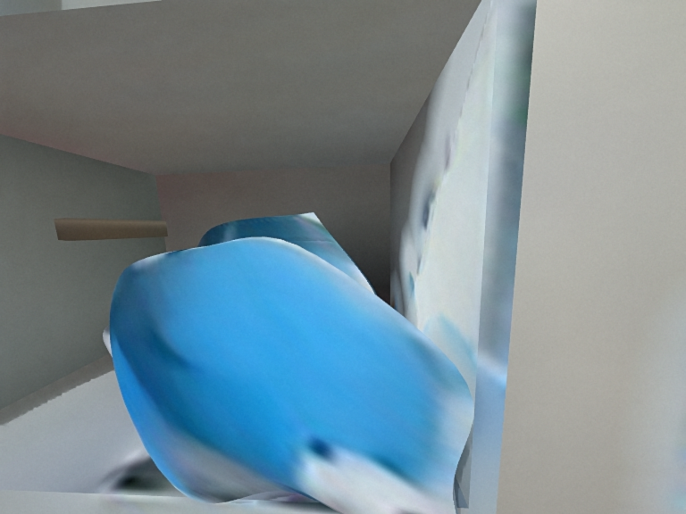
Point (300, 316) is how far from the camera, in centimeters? 7.6 cm
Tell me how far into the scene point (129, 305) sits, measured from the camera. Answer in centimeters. 9.3 cm
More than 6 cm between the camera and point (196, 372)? yep
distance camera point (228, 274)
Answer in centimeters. 8.3 cm
